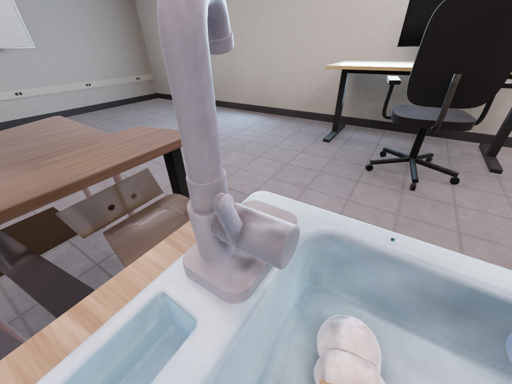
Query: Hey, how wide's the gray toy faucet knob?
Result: 0.023 m
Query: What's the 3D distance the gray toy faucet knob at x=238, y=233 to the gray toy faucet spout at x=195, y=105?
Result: 0.064 m
